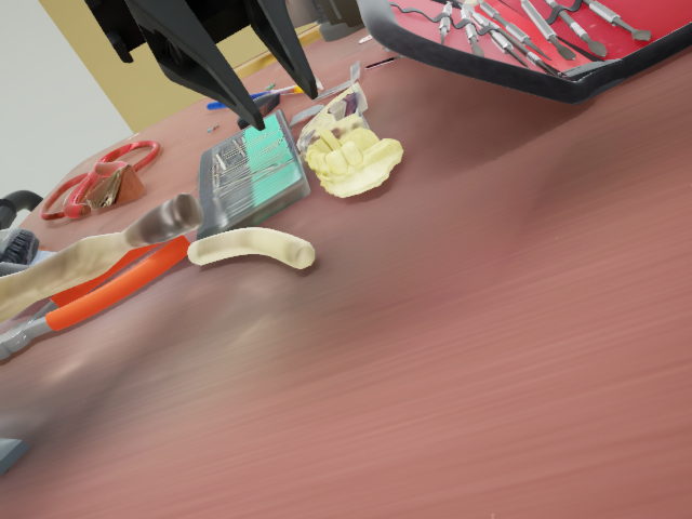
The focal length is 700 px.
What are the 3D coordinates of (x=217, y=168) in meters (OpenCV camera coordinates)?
(-0.080, -0.057, 0.435)

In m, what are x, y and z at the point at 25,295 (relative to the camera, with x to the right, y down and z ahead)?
(-0.167, 0.019, 0.365)

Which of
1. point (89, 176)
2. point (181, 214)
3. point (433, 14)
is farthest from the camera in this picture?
point (89, 176)

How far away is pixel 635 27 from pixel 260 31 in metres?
0.177

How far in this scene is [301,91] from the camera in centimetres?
49.9

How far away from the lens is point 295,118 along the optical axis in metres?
0.455

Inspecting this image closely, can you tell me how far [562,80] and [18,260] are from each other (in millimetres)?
365

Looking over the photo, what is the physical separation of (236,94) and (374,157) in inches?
2.65

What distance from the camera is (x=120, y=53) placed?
0.355m

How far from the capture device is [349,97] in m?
0.402

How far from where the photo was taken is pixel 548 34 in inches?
13.30

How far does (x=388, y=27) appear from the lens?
0.896 feet

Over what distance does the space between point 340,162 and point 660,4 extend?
160 millimetres

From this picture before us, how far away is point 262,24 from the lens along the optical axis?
0.351 m

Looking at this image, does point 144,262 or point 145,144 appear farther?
point 145,144

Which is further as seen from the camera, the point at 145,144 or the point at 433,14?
the point at 145,144

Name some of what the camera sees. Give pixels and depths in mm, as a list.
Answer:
- steel instrument [500,43]: 337 mm
- curved cream rod [235,240]: 317 mm

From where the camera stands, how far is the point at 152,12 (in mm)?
300
